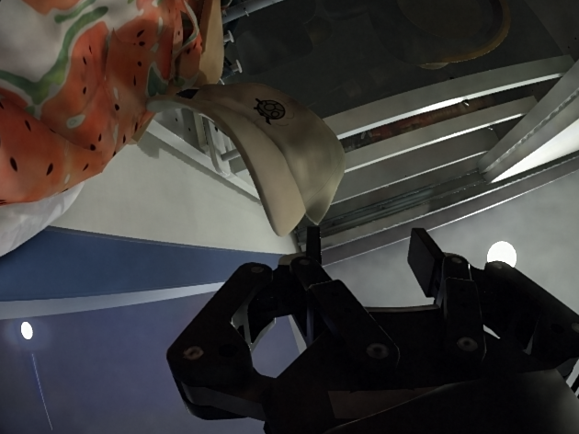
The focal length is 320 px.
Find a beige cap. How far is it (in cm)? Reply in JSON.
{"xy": [270, 132], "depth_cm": 23.3}
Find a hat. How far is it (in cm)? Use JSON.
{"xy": [456, 49], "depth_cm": 48.0}
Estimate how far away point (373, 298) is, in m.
1.117
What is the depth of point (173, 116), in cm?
34.3
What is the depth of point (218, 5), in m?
0.299
